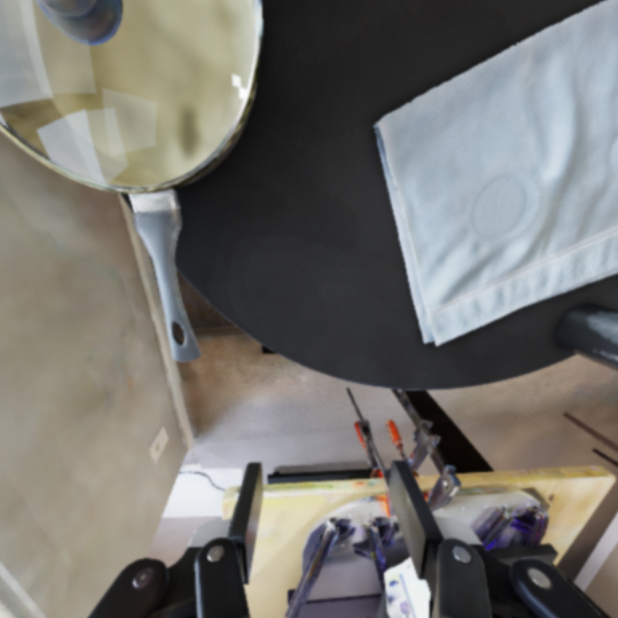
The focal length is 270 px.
### For this image, determine the depth of the dark gray bottle at 587,335. A rough figure will do. Reply in plain English.
The dark gray bottle at 587,335 is at a depth of 42 cm.

### The spot at pixel 343,224: less than 30 cm from camera?
no

### How far is the spot at pixel 212,190 from me, looking through this camera? A rough figure will do. Reply in plain English.
From the viewpoint of this photo, the spot at pixel 212,190 is 36 cm away.

